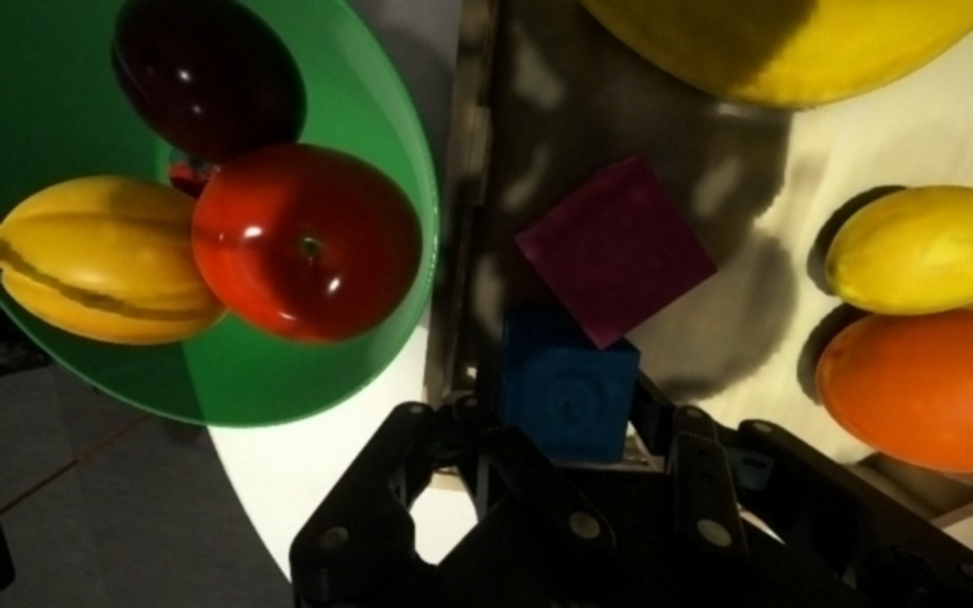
Input: Fingertips: closer than 20 in to the point at (x=254, y=446)?
Output: yes
Input: What lateral offset separates the point at (x=680, y=134) from the gripper's fingertips? [inches] Number only. Count left as positive.
Output: -2
Input: would 2 in of forward travel leave the gripper short of the point at (x=680, y=134)
Output: no
Input: how much to move the arm left or right and up or down so it lines up with the point at (x=663, y=53)
[inches] Number only. Positive means left and down.
Output: [-2, -6]
